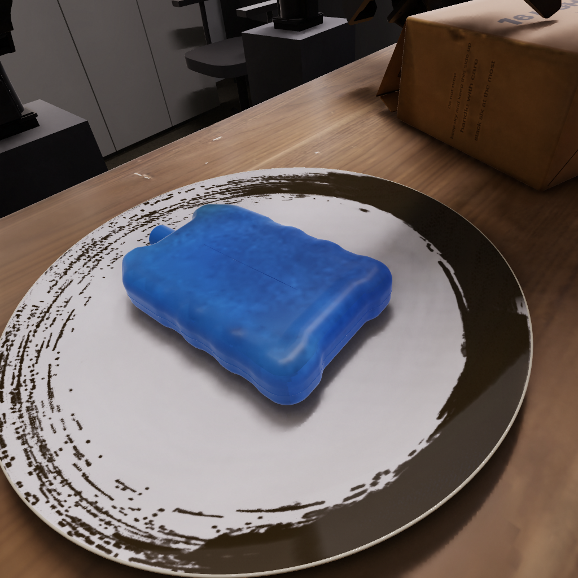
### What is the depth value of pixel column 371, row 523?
13.6 cm

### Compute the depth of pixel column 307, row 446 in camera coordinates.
16.9 cm

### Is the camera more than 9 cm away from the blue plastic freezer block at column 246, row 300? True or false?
True

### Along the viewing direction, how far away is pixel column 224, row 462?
16.7 cm

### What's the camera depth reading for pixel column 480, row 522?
14.7 cm

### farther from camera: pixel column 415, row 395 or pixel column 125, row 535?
Pixel column 415, row 395

